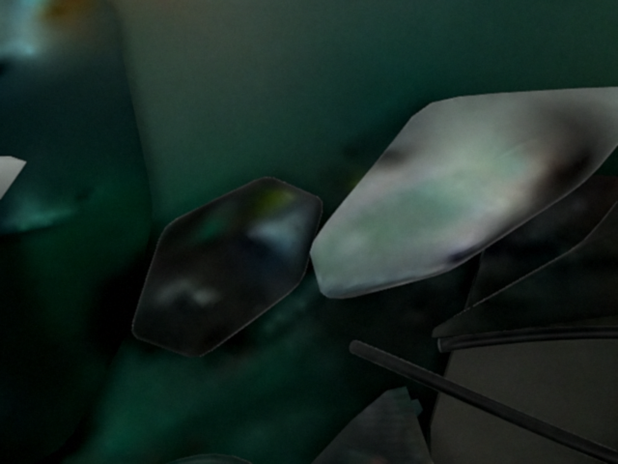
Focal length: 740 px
[request] Q: distance between pixel x=154, y=367 and pixel x=170, y=395 (inches)?
[reply] Approximately 0.6 in.
[request] Depth of pixel x=58, y=123 minus depth of pixel x=170, y=395 (inches)?
[reply] by 2.4 in
[request] I'm trying to tell which is farther from the camera, pixel x=73, y=100 or pixel x=154, y=367.
[reply] Pixel x=73, y=100, I'd say.
[request] Camera distance of pixel x=293, y=190 (inches)?
[reply] Estimated at 14.8 in.
[request] Say how far pixel x=58, y=123 is from pixel x=293, y=190. (in inches)
[reply] About 5.1 in, straight-line.
[request] Estimate the true distance between pixel x=284, y=361 and pixel x=73, y=100. (in inches)
[reply] About 7.2 in, straight-line.
